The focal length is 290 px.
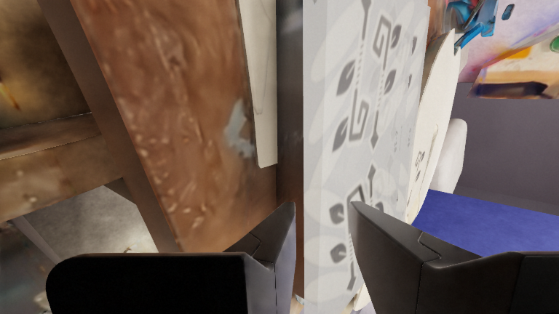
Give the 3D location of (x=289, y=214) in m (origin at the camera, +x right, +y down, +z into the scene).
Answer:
(0.003, 0.019, 0.093)

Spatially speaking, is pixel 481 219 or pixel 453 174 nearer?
pixel 481 219

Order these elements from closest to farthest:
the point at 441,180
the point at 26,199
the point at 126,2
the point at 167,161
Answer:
1. the point at 126,2
2. the point at 167,161
3. the point at 26,199
4. the point at 441,180

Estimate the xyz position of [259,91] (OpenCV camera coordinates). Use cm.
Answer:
(-1.1, -3.7, 16.2)

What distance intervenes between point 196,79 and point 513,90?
2.386 feet

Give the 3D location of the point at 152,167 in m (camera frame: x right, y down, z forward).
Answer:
(-0.055, 0.005, 0.124)

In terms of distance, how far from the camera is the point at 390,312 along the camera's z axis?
7.5 centimetres

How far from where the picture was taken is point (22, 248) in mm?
366

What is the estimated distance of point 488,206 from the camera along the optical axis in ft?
4.471

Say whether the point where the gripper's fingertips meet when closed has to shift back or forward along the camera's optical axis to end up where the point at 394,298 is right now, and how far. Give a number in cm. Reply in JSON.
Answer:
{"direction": "back", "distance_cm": 4.0}

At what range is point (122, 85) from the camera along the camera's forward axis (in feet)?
0.358

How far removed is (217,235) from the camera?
0.523 feet

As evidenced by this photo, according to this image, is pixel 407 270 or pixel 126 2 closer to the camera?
pixel 407 270

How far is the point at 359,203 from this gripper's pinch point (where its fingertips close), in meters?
0.016

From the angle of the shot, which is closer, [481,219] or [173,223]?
[173,223]

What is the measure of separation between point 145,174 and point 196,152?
0.026m

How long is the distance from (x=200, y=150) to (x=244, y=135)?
2.9 centimetres

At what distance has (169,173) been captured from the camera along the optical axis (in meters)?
0.131

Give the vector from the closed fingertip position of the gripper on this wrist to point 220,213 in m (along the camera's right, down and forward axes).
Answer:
(-0.049, 0.008, 0.046)

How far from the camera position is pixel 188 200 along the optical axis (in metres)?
0.141

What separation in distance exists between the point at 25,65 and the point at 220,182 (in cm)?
17.7

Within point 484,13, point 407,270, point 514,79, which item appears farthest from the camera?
point 514,79

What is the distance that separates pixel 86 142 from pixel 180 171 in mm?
87

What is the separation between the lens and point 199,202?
14.6 cm

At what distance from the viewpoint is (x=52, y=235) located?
92.0cm

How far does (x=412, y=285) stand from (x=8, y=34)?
0.276 meters

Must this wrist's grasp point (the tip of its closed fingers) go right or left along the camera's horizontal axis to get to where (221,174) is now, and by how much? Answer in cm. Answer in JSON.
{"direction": "left", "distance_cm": 4.8}
